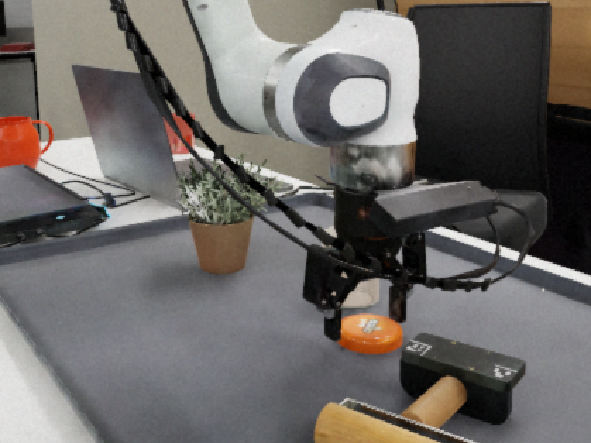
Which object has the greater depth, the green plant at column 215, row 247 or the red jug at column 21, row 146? red jug
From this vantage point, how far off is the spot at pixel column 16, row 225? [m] 1.189
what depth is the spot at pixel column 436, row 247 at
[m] 1.136
